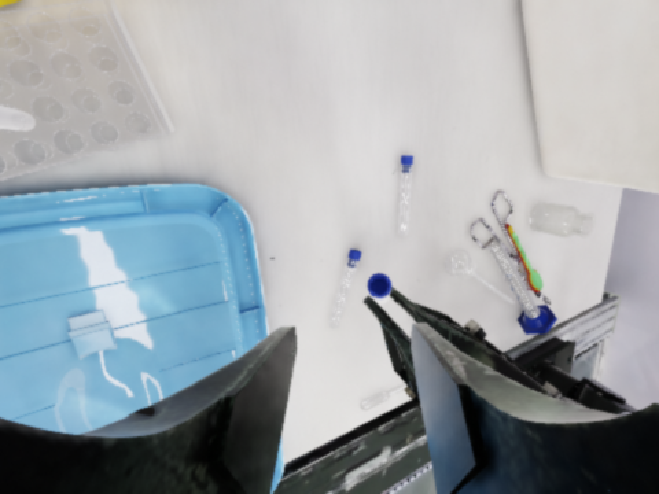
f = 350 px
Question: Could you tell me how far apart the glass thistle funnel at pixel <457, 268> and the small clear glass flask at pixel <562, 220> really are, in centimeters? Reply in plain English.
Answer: Measured point to point, the glass thistle funnel at pixel <457, 268> and the small clear glass flask at pixel <562, 220> are 15.7 cm apart.

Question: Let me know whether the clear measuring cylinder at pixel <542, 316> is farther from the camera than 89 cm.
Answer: no

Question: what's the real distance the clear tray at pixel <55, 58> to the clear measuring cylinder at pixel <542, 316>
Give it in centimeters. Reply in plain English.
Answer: From the clear tray at pixel <55, 58> to the clear measuring cylinder at pixel <542, 316> it is 59.3 cm.

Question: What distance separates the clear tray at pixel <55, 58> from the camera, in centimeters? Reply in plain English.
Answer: The clear tray at pixel <55, 58> sits 23.3 cm from the camera.

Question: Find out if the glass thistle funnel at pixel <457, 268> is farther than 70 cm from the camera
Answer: no

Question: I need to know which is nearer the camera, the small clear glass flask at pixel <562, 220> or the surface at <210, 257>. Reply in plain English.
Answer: Measured from the camera, the closer of the small clear glass flask at pixel <562, 220> and the surface at <210, 257> is the surface at <210, 257>.

